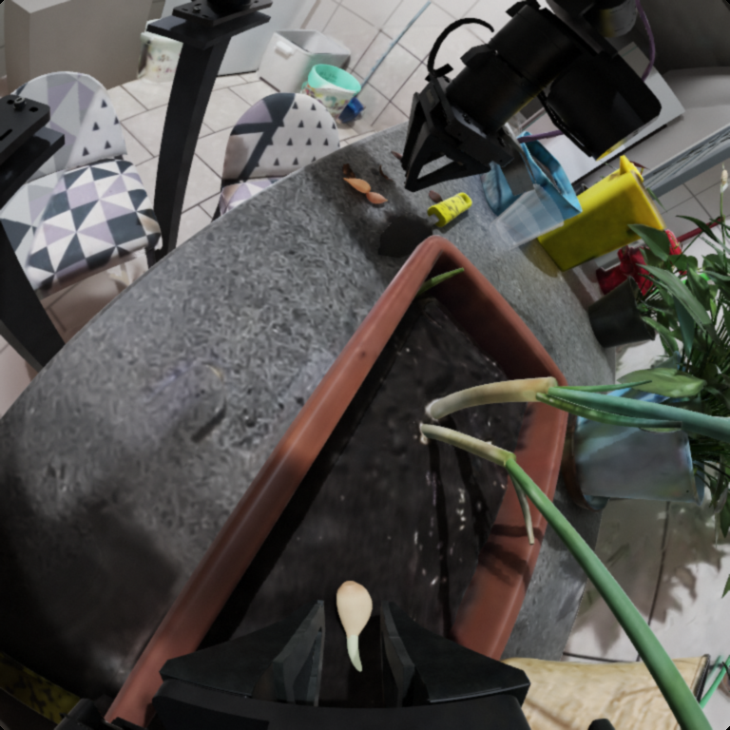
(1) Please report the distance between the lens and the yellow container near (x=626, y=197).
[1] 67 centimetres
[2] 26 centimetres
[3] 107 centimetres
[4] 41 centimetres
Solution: [4]
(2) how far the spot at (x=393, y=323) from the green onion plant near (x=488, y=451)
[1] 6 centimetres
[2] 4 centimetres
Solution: [1]
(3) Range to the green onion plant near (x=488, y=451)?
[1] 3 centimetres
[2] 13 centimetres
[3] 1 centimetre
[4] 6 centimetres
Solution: [2]
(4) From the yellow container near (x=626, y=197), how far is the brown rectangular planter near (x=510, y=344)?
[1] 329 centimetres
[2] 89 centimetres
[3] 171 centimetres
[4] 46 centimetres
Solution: [4]
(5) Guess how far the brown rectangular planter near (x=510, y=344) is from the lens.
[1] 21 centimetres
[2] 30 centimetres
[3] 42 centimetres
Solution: [1]
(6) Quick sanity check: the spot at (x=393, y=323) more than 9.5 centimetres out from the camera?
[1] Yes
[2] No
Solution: [1]
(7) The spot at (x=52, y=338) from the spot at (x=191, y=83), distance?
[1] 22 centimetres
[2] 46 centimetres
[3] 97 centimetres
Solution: [2]
